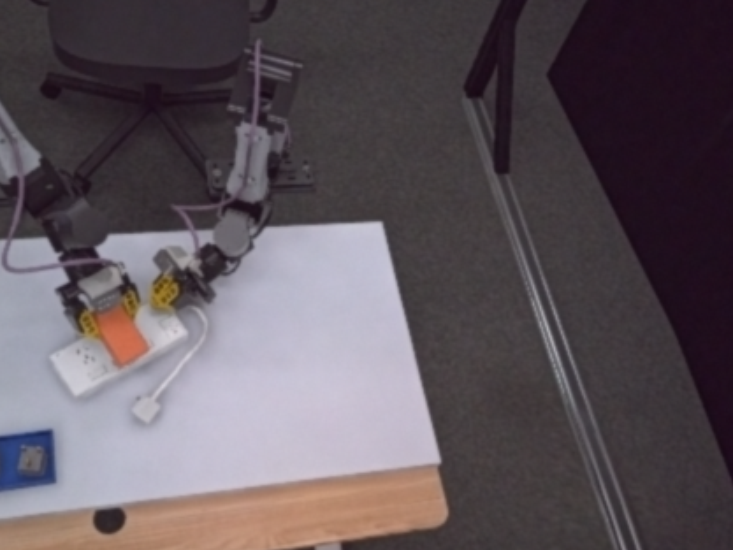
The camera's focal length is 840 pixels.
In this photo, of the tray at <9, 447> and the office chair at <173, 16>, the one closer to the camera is the tray.
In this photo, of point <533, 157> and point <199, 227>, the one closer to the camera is point <199, 227>.
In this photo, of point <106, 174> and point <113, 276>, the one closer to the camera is point <113, 276>.
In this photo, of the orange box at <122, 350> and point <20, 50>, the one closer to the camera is the orange box at <122, 350>.
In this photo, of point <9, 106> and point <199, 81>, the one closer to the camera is point <199, 81>.
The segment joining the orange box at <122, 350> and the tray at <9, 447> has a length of 0.23 m.
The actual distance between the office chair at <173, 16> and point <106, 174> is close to 0.52 m.
